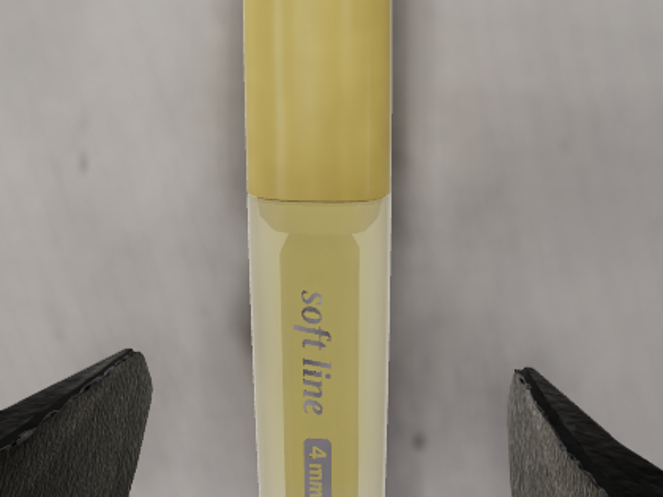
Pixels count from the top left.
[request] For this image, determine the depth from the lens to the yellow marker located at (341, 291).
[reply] About 0.152 meters
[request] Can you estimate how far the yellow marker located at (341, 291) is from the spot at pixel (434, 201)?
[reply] About 0.026 meters
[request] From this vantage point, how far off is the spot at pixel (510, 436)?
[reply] About 0.143 meters
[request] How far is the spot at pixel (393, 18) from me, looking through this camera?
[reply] About 0.153 meters
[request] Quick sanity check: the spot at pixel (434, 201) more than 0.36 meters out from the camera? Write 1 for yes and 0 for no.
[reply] 0
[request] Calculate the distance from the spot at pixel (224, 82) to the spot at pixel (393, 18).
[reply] About 0.032 meters
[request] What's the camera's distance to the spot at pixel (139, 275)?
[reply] About 0.172 meters
